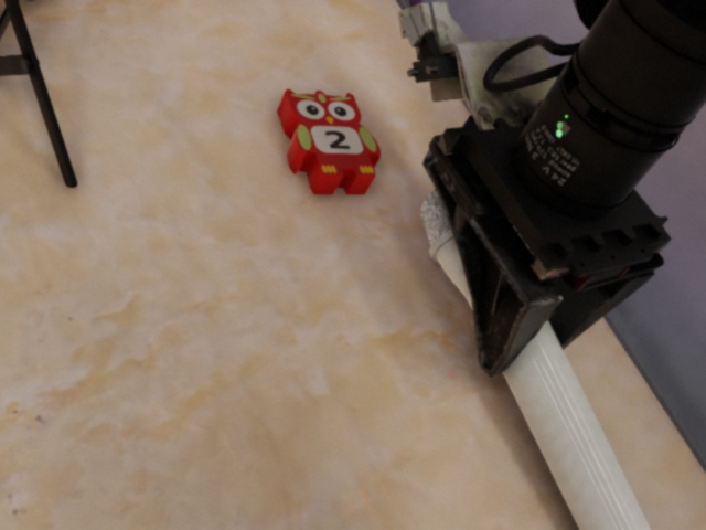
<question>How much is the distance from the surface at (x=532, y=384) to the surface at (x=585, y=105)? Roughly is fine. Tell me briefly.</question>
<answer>About 15 centimetres apart.</answer>
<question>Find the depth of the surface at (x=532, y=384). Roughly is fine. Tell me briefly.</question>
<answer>43 centimetres from the camera.</answer>
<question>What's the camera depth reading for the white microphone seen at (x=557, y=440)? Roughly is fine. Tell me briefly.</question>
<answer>Close to 42 centimetres.</answer>
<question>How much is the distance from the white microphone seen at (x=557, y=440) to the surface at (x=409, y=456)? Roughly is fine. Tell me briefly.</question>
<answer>Straight line: 7 centimetres.</answer>
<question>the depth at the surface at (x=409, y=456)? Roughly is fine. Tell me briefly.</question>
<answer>The camera is 42 centimetres from the surface at (x=409, y=456).</answer>
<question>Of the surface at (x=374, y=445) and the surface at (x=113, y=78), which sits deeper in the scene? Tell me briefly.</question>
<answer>It's the surface at (x=113, y=78).</answer>
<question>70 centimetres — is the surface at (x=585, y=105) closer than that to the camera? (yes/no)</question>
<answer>Yes</answer>
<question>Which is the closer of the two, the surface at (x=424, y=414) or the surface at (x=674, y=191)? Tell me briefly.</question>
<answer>It's the surface at (x=424, y=414).</answer>
